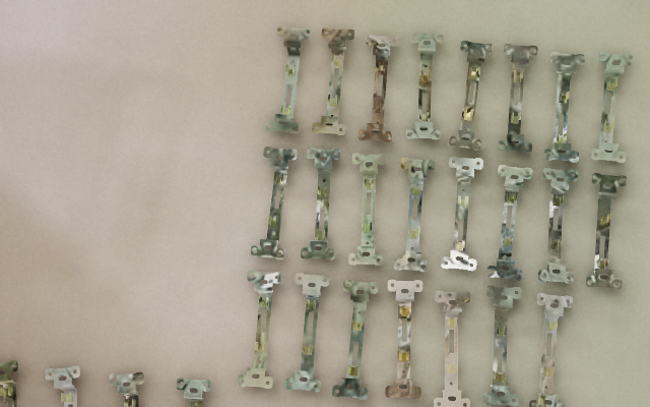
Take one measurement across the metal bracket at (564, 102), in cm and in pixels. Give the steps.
Physical span ≈ 10.0 cm
Edge pixels: (561, 160), (567, 53)
Apparent span = √((567 - 561)² + (160 - 53)²) = 107 px
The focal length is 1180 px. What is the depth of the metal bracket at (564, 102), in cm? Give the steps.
Depth = focal length · physical span / apparent span = 1180 · 10.0 / 107 = 110.3 cm
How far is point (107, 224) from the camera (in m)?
1.088
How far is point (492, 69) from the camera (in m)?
1.099
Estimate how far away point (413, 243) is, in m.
1.062
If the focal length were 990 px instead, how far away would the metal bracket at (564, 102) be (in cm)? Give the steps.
Depth = focal length · physical span / apparent span = 990 · 10.0 / 107 = 92.5 cm
